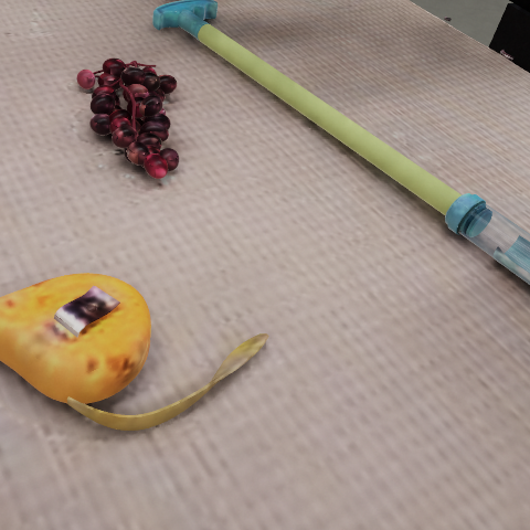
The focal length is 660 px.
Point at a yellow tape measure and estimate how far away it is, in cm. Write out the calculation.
Pixel: (108, 327)
Opposite edges: (86, 416), (133, 288)
Span in pixels = sqrt((133 - 86)^2 + (416 - 288)^2) = 136 px
Real span: about 7.5 cm
Distance = focal length * real span / span in pixels = 660 * 7.5 / 136 = 36.4 cm
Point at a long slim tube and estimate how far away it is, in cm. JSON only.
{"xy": [488, 223], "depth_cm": 45.7}
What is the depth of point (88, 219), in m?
0.451
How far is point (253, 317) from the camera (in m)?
0.404
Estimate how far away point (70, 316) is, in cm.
33.7
